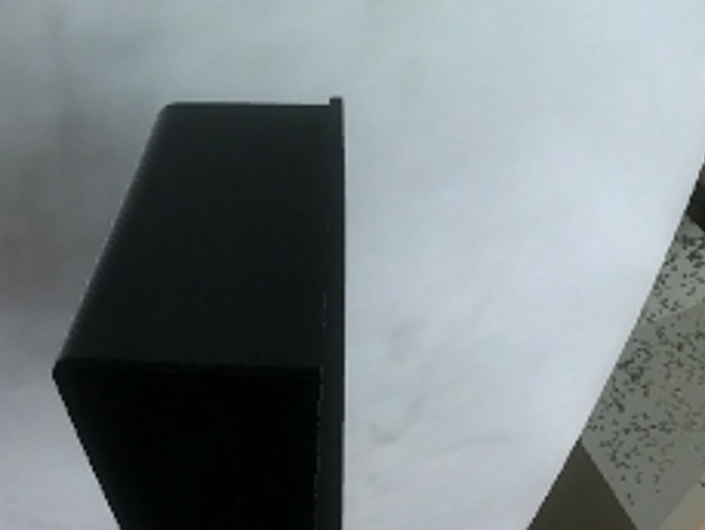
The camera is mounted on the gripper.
Let me know the depth of point (518,57). Answer: about 8.4 inches
Compute the depth of the black container @ (223,272) in camera coordinates. Answer: about 4.0 inches
Calculate the distance from point (23,93) to the black container @ (223,272). Answer: about 4.0 inches
How far from point (90,448) is point (374,186)? Answer: about 5.7 inches
Tell which is farther away: point (186,118) or point (90,448). Answer: point (186,118)
Between point (374,186) and point (23,93), which is at greater depth? Answer: point (374,186)
